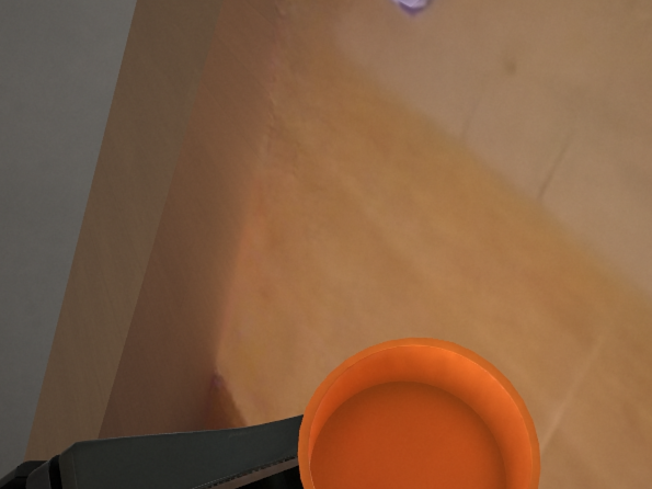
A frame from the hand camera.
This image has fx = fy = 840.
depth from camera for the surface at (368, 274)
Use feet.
6.6 feet

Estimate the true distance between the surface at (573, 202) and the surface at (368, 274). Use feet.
2.2 feet

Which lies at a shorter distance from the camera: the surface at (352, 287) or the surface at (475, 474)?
the surface at (475, 474)

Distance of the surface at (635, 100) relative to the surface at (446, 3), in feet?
2.1 feet

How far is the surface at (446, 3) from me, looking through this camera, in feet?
6.1 feet

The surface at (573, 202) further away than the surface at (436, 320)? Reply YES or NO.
NO

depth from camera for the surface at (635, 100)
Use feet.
4.4 feet

